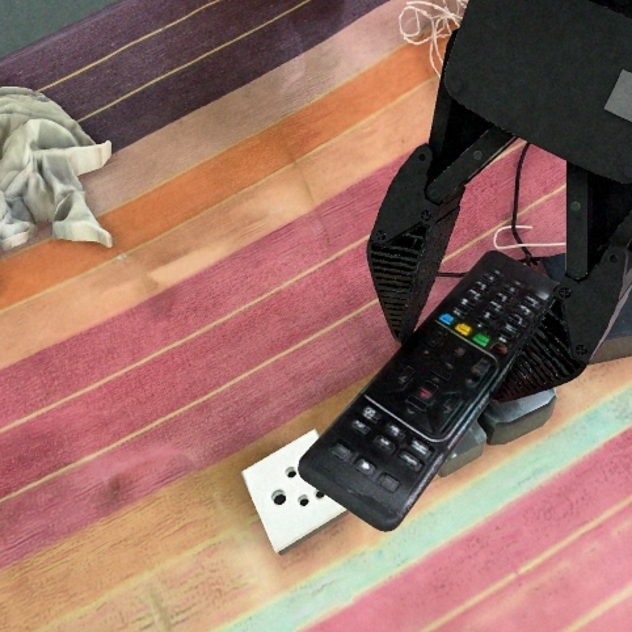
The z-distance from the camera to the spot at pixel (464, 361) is 0.365 m.
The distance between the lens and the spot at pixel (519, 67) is 0.266 m.
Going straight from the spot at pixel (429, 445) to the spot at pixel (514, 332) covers 0.085 m.
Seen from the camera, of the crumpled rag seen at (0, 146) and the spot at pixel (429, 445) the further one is the crumpled rag seen at (0, 146).
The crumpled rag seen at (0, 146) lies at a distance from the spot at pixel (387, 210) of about 0.378 m.
